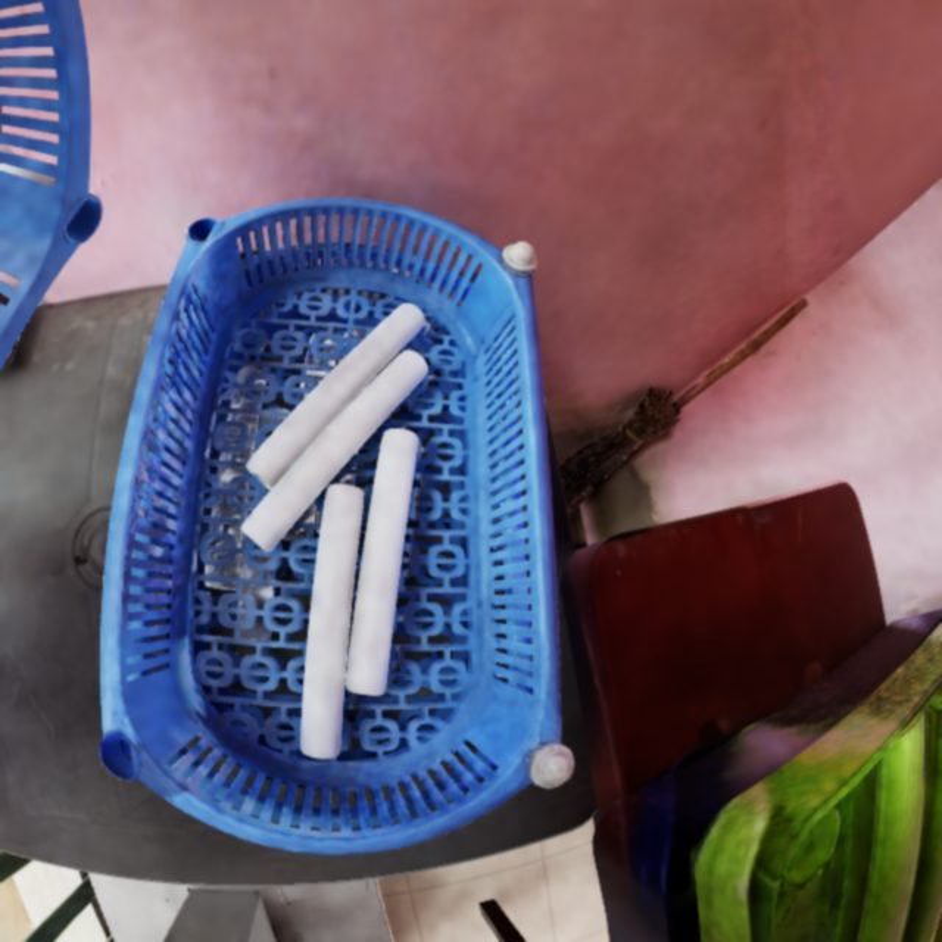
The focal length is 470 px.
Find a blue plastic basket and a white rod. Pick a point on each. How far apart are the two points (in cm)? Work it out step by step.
Blue plastic basket: at (533, 720), depth ≈ 19.0 cm
White rod: at (359, 663), depth ≈ 21.0 cm
Offset in the image plane ≈ 8.4 cm
Depth offset = 21.0 - 19.0 = 2.0 cm
Distance = √(offset in the image plane² + depth offset²) = √(8.4² + 2.0²) = 8.6 cm
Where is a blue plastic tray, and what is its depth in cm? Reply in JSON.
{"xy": [68, 214], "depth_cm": 11.0}
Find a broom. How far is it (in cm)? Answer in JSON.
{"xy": [583, 467], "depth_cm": 85.7}
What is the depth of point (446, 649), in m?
0.243
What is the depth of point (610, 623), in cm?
26.4
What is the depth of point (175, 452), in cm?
21.2
